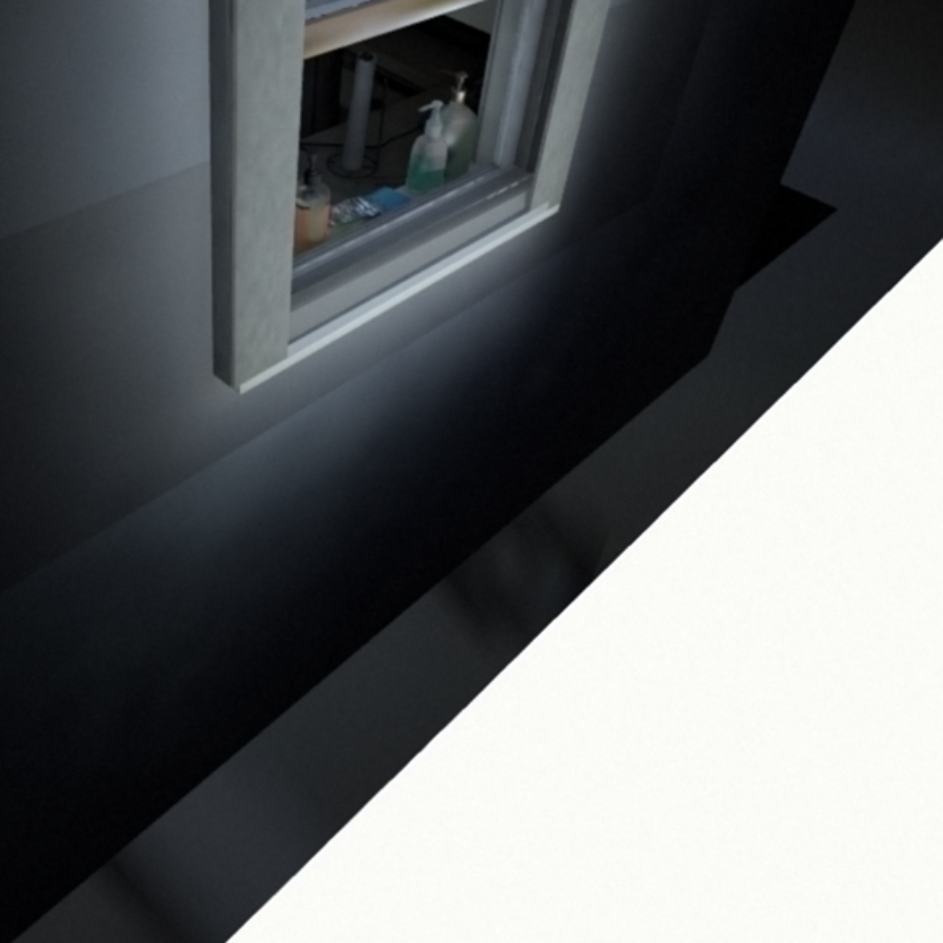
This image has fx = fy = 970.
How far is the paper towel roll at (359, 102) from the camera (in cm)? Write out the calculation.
Physical size ≈ 28.3 cm
Endpoints: (350, 170), (367, 52)
Size in the image = √((367 - 350)² + (170 - 52)²) = 119 px
Depth = focal length · physical size / size in the image = 970 · 28.3 / 119 = 230.7 cm
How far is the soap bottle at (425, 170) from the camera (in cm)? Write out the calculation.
Physical size ≈ 10.3 cm
Endpoints: (422, 191), (431, 137)
Size in the image = √((431 - 422)² + (191 - 137)²) = 55 px
Depth = focal length · physical size / size in the image = 970 · 10.3 / 55 = 181.7 cm
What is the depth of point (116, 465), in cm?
134.4
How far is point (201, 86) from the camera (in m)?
1.11
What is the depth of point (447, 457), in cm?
217.8
